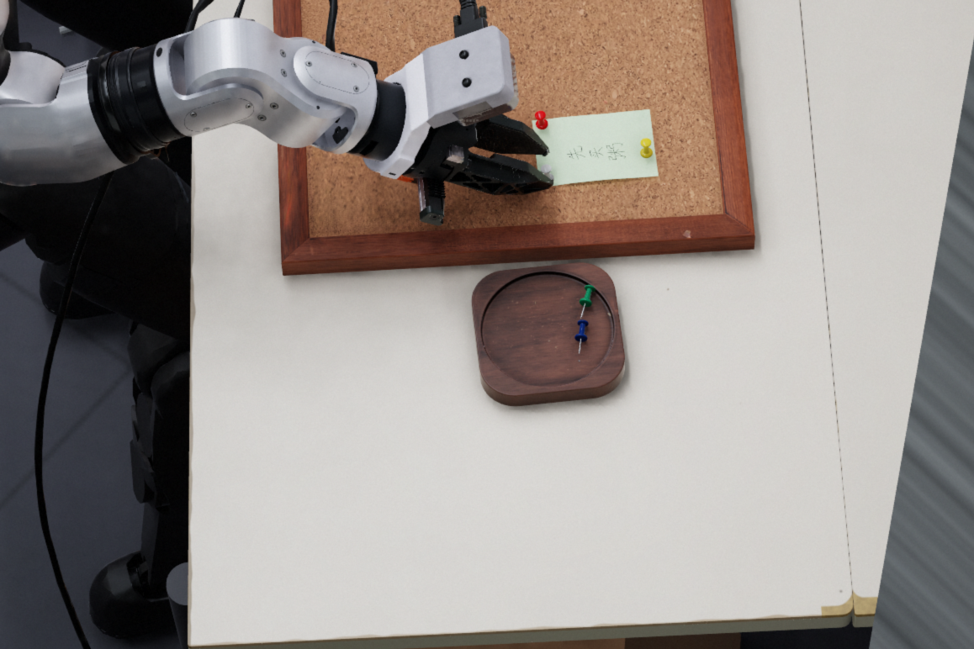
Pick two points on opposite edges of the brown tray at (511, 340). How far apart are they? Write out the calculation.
Physical size ≈ 9.1 cm
Edges: (475, 342), (620, 326)
Apparent size = √((620 − 475)² + (342 − 326)²) = 146 px
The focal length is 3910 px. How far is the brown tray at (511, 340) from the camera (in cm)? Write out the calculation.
Depth = focal length × physical size / apparent size = 3910 × 9.1 / 146 = 243.7 cm
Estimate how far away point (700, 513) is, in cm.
238.0
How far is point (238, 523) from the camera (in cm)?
237.9
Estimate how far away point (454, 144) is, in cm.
239.8
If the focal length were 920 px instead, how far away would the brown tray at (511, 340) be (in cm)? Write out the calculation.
Depth = focal length × physical size / apparent size = 920 × 9.1 / 146 = 57.3 cm
